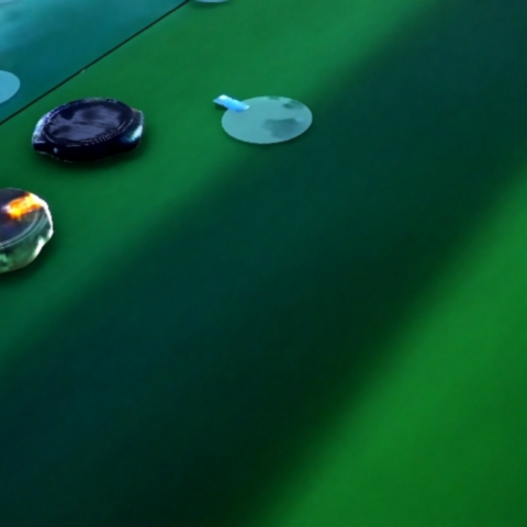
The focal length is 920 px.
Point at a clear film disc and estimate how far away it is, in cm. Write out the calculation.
Location: (258, 124)
Opposite edges: (221, 119), (311, 121)
Size in pixels = √((311 − 221)² + (121 − 119)²) = 90 px
Physical size ≈ 4.4 cm
Depth = focal length × physical size / size in pixels = 920 × 4.4 / 90 = 45.0 cm
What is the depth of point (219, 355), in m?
0.328
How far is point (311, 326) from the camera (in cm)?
33.5
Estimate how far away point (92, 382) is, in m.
0.323
